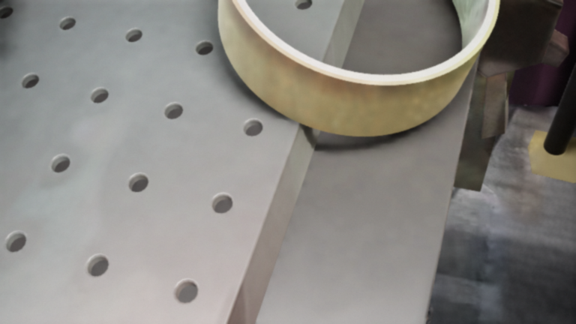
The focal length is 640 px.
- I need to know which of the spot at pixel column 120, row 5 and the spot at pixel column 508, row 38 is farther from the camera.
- The spot at pixel column 508, row 38
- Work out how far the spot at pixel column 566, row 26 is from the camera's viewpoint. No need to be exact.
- 102 centimeters
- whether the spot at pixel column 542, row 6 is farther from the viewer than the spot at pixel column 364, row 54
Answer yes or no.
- Yes
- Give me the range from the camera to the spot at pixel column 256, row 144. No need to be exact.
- 18 centimeters
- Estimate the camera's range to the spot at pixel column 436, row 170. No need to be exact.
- 18 centimeters
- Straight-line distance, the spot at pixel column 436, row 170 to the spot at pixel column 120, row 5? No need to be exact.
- 12 centimeters
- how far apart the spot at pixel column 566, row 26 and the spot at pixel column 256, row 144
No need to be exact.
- 98 centimeters
